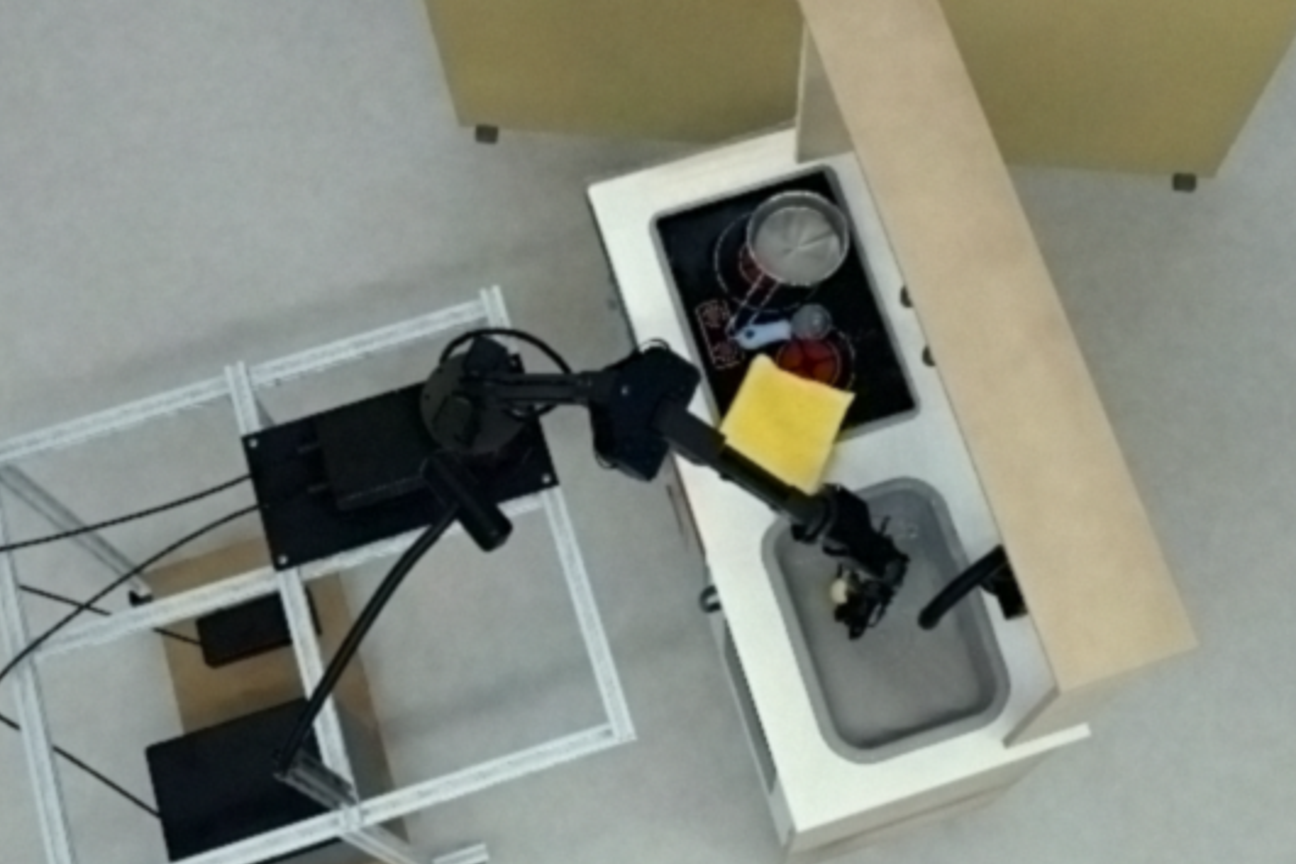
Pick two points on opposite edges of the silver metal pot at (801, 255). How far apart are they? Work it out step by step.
Physical span ≈ 8.0 cm
Opposite edges: (749, 222), (795, 290)
Span in pixels = sqrt((795 - 749)^2 + (290 - 222)^2) = 82 px
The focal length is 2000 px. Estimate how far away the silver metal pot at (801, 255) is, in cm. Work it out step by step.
Distance = focal length * physical span / span in pixels = 2000 * 8.0 / 82 = 195.1 cm
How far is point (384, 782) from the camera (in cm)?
238.6
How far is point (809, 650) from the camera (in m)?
1.872
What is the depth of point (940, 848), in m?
2.448
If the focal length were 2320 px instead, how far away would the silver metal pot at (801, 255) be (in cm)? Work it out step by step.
Distance = focal length * physical span / span in pixels = 2320 * 8.0 / 82 = 226.3 cm
